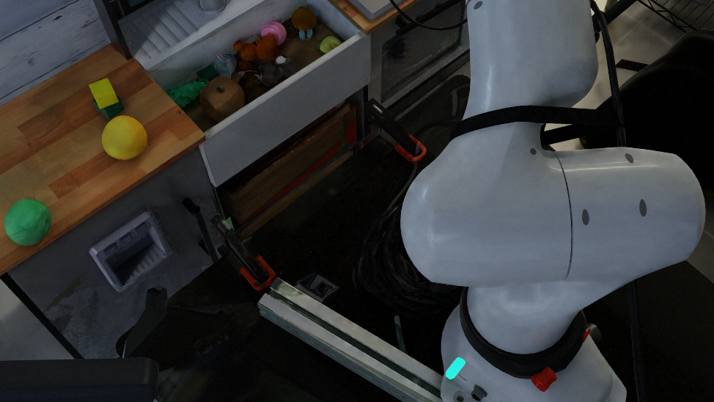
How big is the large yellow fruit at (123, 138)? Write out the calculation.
Actual size ≈ 6.4 cm
Endpoints: (108, 154), (139, 122)
Size in pixels = √((139 − 108)² + (154 − 122)²) = 45 px
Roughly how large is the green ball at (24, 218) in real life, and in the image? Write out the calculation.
Actual size ≈ 6.0 cm
Endpoints: (12, 206), (43, 237)
Size in pixels = √((43 − 12)² + (237 − 206)²) = 44 px
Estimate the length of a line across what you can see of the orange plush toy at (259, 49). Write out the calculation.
Actual size ≈ 7.0 cm
Endpoints: (239, 56), (277, 44)
Size in pixels = √((277 − 239)² + (56 − 44)²) = 40 px
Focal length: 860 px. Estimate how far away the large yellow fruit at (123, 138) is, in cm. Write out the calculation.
Distance from the camera = focal length × actual size ÷ size in pixels = 860 × 6.4 ÷ 45 = 122.3 cm
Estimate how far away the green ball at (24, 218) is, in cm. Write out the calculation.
Distance from the camera = focal length × actual size ÷ size in pixels = 860 × 6.0 ÷ 44 = 117.3 cm
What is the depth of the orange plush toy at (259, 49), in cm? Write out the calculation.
Distance from the camera = focal length × actual size ÷ size in pixels = 860 × 7.0 ÷ 40 = 150.5 cm
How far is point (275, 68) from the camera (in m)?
1.490
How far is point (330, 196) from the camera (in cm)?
115.3
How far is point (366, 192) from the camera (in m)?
1.148
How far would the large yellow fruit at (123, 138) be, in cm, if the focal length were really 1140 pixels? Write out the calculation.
Distance from the camera = focal length × actual size ÷ size in pixels = 1140 × 6.4 ÷ 45 = 162.1 cm
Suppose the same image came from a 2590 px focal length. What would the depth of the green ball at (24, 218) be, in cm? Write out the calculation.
Distance from the camera = focal length × actual size ÷ size in pixels = 2590 × 6.0 ÷ 44 = 353.2 cm
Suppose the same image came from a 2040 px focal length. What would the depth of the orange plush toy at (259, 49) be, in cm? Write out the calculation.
Distance from the camera = focal length × actual size ÷ size in pixels = 2040 × 7.0 ÷ 40 = 357.0 cm
